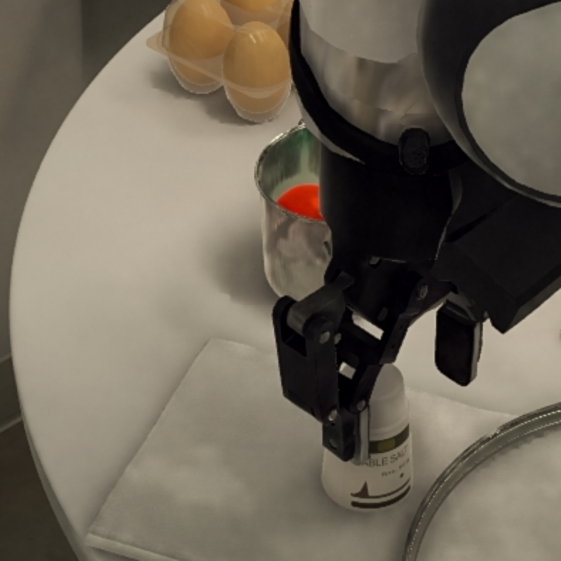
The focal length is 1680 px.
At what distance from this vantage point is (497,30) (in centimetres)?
47.7

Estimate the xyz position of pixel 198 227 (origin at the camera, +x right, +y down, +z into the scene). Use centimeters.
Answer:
(-4.7, -3.0, 96.5)

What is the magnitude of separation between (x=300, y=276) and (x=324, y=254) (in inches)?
0.91

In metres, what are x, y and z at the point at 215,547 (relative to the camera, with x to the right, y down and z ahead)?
(-0.030, 0.123, 0.771)

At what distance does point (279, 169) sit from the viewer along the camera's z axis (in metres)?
0.93

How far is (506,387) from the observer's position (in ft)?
2.83

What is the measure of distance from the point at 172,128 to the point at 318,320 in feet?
1.30

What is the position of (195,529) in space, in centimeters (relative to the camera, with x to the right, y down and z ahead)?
(-4.0, 11.6, 77.9)

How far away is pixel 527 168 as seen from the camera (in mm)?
497

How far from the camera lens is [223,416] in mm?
838

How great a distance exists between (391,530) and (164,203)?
28.5 centimetres

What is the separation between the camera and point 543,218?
0.60 meters

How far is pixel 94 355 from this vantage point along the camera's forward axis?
0.89 m

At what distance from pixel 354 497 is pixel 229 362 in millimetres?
120

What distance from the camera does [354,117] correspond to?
62.1cm

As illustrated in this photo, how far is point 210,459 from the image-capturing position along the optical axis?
2.674 feet
